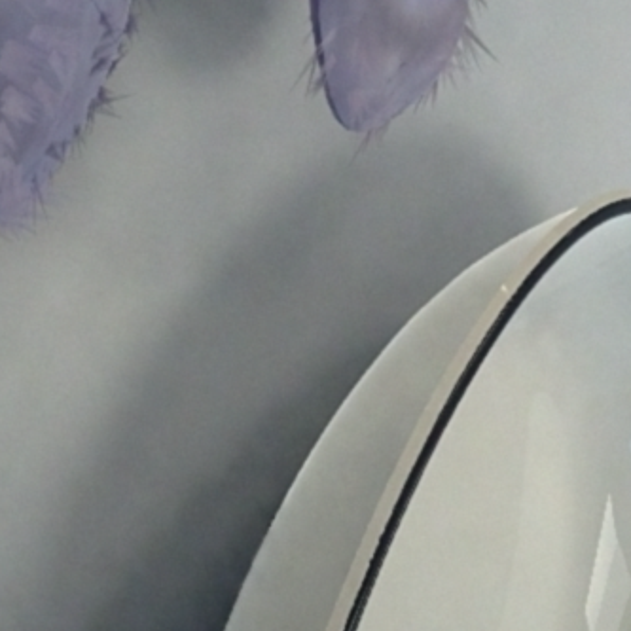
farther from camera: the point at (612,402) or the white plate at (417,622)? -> point at (612,402)
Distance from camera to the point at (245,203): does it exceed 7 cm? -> yes
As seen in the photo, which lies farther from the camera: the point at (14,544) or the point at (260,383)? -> point at (260,383)
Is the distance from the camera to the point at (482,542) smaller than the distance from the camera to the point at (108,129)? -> no
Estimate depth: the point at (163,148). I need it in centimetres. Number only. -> 12.9
